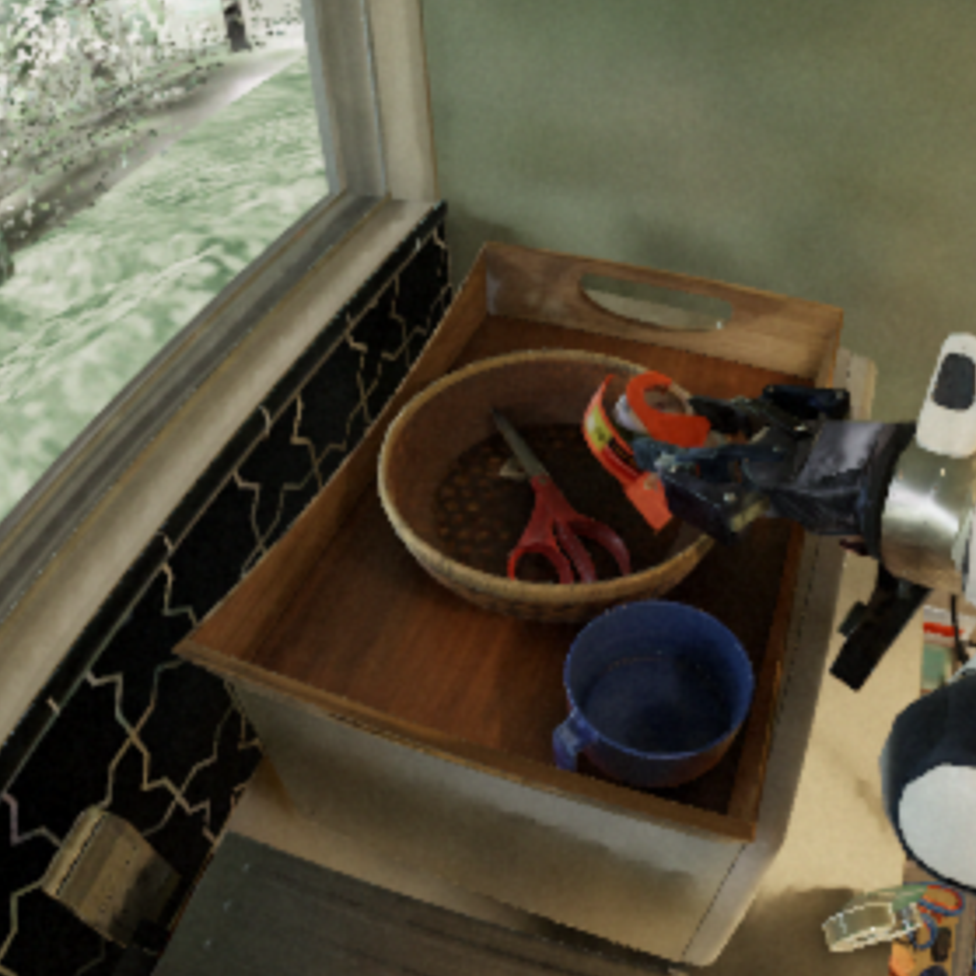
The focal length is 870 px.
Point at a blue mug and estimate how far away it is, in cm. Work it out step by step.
Position in the image: (690, 701)
Edges: (567, 677), (747, 710)
Apparent size = √((747 - 567)² + (710 - 677)²) = 183 px
Physical size ≈ 10.8 cm
Depth = focal length · physical size / apparent size = 870 · 10.8 / 183 = 51.3 cm
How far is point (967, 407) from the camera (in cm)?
38.0
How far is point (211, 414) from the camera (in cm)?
70.8
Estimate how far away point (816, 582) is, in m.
0.592
